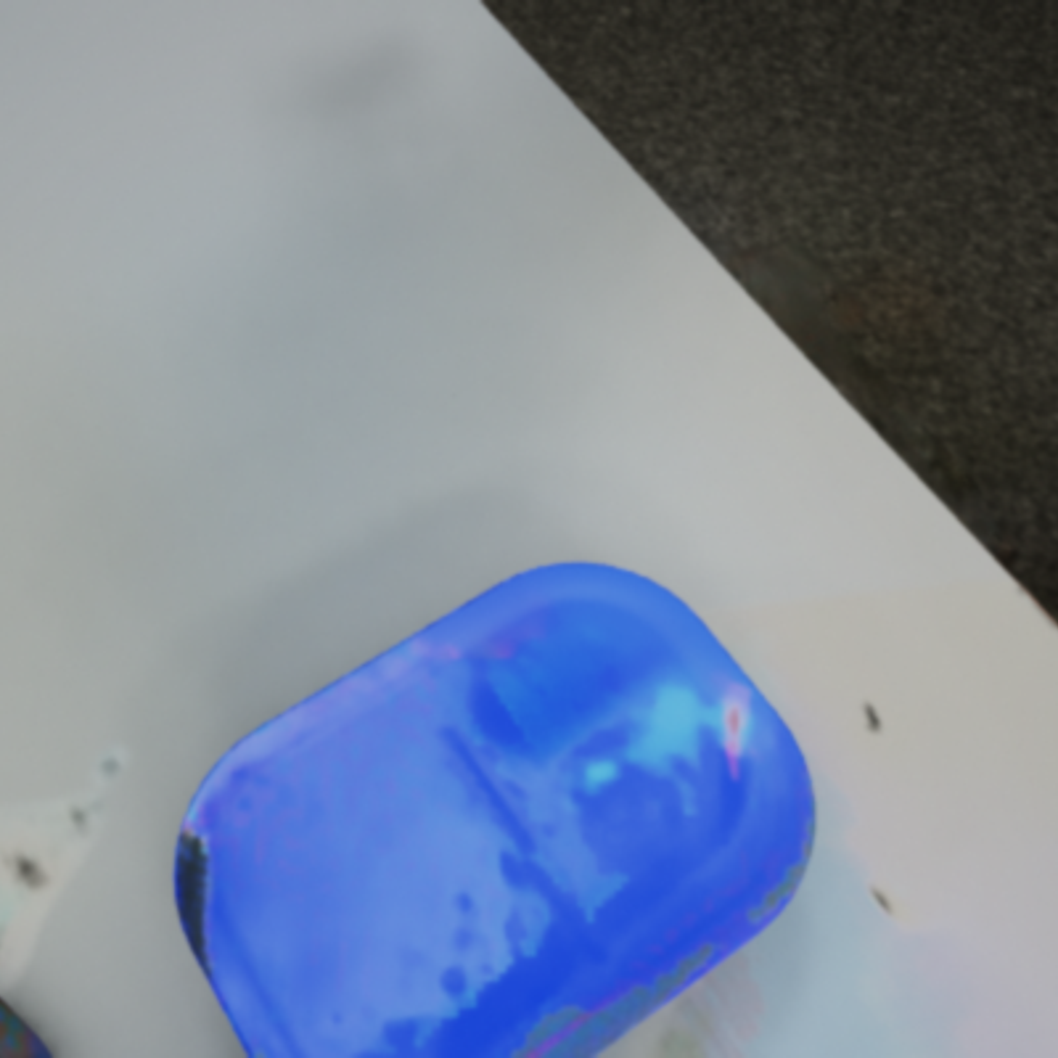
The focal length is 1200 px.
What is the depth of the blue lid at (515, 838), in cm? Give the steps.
True size ≈ 13.3 cm
Edges: (224, 1012), (760, 693)
Size in the image = √((760 − 224)² + (1012 − 693)²) = 624 px
Depth = focal length × true size / size in the image = 1200 × 13.3 / 624 = 25.6 cm
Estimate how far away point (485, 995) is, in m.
0.243
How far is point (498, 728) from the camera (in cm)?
27.0
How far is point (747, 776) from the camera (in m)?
0.266
